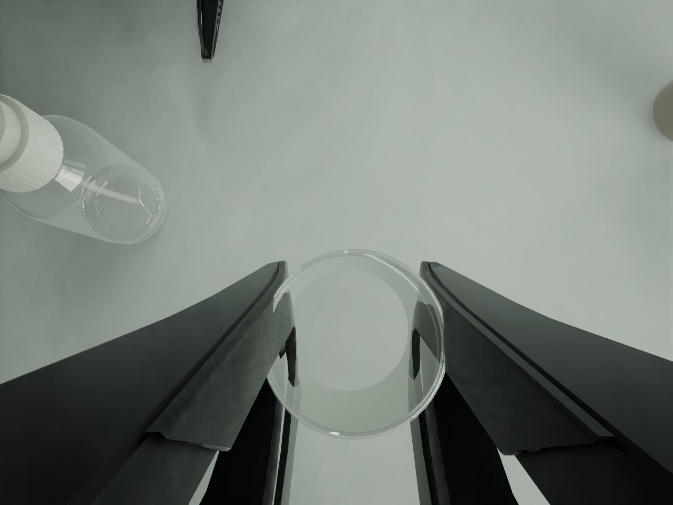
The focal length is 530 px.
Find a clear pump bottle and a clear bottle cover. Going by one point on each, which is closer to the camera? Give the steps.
Clear pump bottle: pixel (98, 183), depth ≈ 15.5 cm
Clear bottle cover: pixel (373, 373), depth ≈ 6.4 cm
Compare the depths: 6.4 < 15.5
Closer to the camera: clear bottle cover
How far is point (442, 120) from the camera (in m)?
0.224
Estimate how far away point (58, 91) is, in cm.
22.4
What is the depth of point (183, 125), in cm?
22.2
